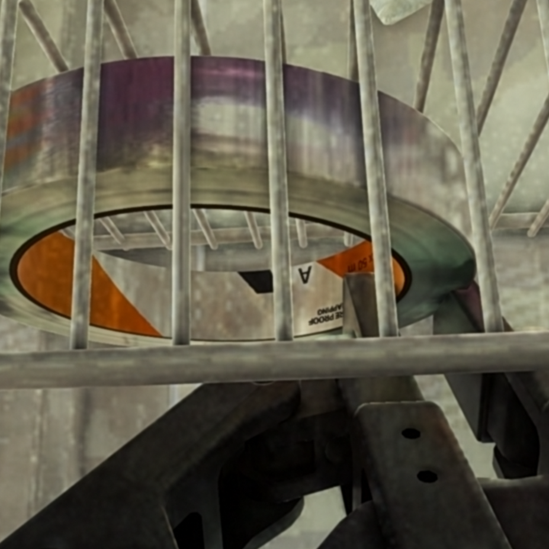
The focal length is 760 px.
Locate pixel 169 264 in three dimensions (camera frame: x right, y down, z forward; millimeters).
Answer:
(-33, -3, 234)

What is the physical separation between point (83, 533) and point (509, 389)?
0.075m

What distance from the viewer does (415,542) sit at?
0.079 m

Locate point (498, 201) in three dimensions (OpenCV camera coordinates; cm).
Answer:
(5.8, -1.9, 19.7)

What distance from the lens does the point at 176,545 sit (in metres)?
0.086

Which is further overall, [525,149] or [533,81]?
[533,81]

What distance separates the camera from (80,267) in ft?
0.324

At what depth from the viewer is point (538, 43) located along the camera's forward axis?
9.74 inches

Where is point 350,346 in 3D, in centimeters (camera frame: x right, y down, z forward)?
(0.9, 0.9, 8.9)

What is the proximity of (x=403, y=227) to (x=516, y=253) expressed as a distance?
112mm

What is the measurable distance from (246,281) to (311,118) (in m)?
0.090

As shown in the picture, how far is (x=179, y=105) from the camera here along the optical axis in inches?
4.17

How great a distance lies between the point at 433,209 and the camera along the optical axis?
0.121m

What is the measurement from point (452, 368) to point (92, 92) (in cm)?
6.2

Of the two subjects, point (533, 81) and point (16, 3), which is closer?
point (16, 3)

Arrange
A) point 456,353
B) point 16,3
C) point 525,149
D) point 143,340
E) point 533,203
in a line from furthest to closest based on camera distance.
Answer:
point 533,203 → point 143,340 → point 525,149 → point 16,3 → point 456,353

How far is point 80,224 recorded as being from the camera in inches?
3.97

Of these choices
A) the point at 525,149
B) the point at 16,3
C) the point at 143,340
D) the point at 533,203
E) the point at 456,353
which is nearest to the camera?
the point at 456,353

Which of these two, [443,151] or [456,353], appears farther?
[443,151]

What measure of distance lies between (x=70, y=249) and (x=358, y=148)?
88 millimetres

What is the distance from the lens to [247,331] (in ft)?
0.631

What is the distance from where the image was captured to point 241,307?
0.195 meters

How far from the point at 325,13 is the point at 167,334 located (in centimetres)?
12.9
